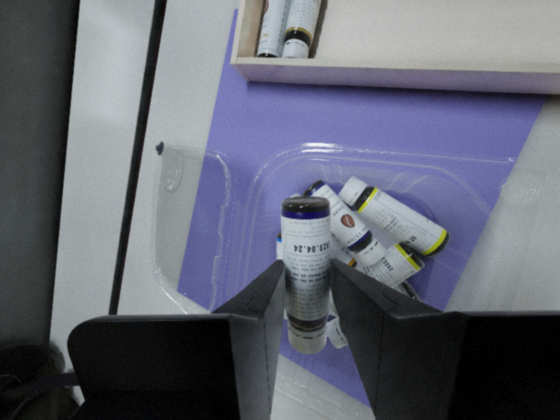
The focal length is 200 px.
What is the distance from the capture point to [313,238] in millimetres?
88

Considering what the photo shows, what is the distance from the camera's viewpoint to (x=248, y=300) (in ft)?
0.204

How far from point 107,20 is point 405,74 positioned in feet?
1.242

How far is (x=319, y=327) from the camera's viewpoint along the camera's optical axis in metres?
0.101

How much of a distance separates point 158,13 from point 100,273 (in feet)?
1.226

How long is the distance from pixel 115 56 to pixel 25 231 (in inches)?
12.28

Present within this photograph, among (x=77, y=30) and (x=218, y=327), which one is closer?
(x=218, y=327)

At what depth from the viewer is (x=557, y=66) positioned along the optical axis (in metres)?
0.109

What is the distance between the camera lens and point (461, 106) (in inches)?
5.77

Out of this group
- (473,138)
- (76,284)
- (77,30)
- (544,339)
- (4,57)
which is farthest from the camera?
(76,284)

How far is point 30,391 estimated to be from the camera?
0.334 m

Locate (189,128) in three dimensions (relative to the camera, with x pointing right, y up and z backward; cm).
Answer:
(-10.6, 9.5, -23.6)

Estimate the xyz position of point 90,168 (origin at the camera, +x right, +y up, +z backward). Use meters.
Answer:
(-0.287, 0.063, -0.307)

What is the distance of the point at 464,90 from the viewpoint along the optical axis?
0.476 feet

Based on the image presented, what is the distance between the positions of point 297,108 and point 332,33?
6.3 centimetres

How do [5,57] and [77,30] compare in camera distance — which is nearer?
[5,57]

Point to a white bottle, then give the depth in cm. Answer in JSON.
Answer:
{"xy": [299, 264], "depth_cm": 9.1}

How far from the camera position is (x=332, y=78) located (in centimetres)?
16.4
